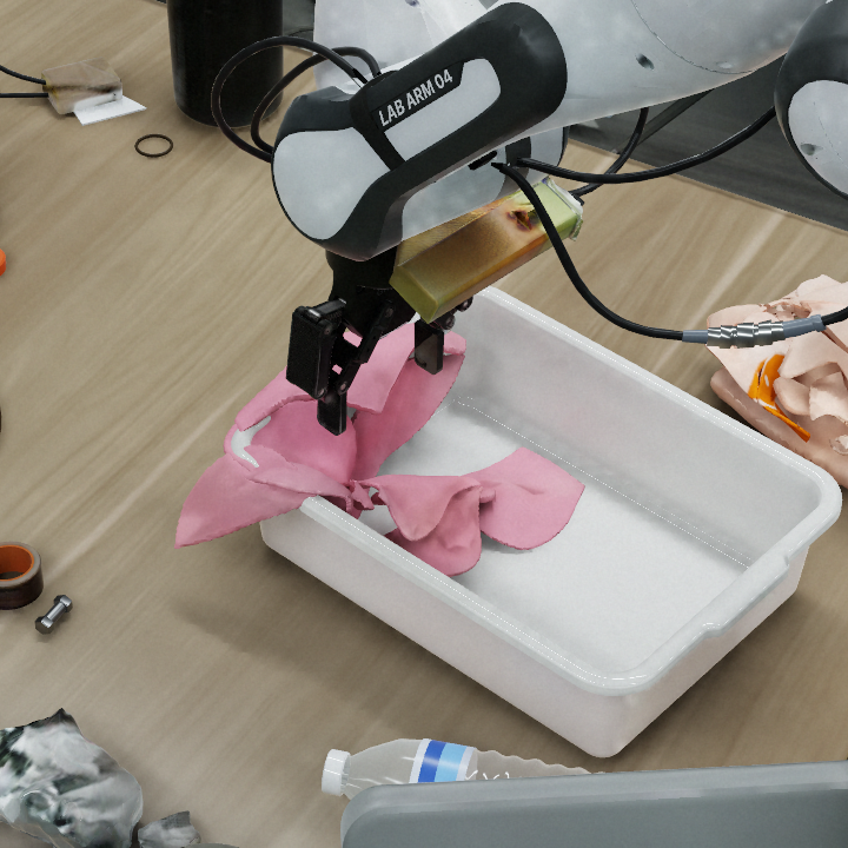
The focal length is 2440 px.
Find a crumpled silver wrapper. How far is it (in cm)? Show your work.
Position in the image: (73, 777)
Opposite edges: (38, 839), (80, 730)
Span in the image = sqrt((80 - 38)^2 + (839 - 730)^2) = 117 px
Actual span ≈ 7.2 cm
Distance from the camera = focal length * actual span / span in the image = 2440 * 7.2 / 117 = 150.2 cm
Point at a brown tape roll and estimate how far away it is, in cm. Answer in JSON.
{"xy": [20, 562], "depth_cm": 168.7}
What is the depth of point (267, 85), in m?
2.106
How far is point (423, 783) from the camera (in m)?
0.763
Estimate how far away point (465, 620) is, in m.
1.590
